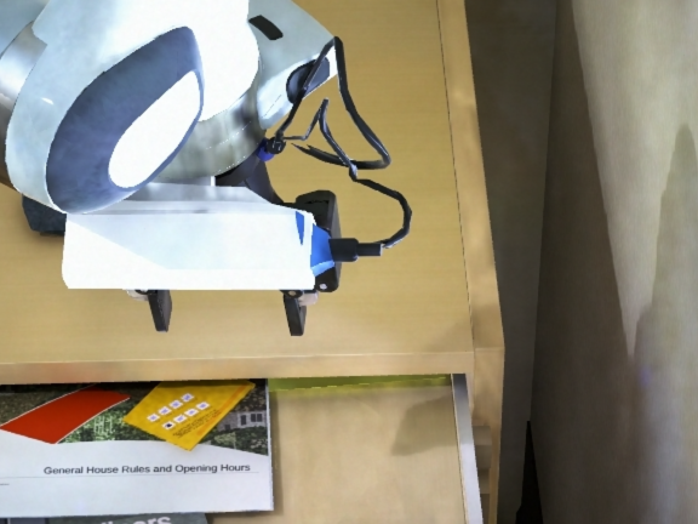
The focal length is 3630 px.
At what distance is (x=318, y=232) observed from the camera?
1.900 metres

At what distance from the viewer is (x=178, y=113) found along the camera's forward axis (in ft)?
6.004

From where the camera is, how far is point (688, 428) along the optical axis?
2.160 metres

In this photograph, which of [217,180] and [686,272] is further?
[686,272]

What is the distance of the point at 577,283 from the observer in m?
2.734

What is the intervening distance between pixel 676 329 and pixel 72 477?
1.251 ft

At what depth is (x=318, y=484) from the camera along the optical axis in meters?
2.239

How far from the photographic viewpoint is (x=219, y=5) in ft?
6.054

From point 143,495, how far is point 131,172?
0.441 m

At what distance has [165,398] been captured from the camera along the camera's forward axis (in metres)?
2.284

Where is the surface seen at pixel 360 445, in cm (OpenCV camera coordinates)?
(0.7, 11.5, 226.5)

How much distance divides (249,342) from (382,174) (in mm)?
189

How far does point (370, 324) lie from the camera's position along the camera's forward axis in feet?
7.543

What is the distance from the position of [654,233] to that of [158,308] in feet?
1.238

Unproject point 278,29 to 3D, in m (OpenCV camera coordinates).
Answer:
(-0.038, -0.125, 1.950)

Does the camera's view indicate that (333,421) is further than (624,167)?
No

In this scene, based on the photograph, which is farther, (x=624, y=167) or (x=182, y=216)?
(x=624, y=167)

